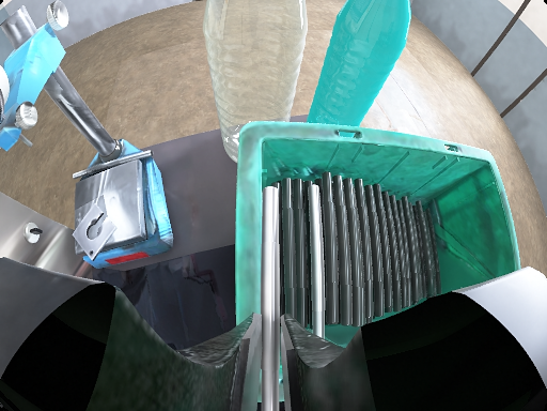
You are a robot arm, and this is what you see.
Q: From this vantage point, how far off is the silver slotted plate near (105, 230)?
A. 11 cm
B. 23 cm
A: B. 23 cm
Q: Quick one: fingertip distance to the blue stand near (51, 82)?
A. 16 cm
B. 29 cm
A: B. 29 cm
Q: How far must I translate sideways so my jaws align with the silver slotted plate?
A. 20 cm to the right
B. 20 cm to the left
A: B. 20 cm to the left
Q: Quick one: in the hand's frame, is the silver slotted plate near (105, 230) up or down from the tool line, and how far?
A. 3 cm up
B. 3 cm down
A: B. 3 cm down
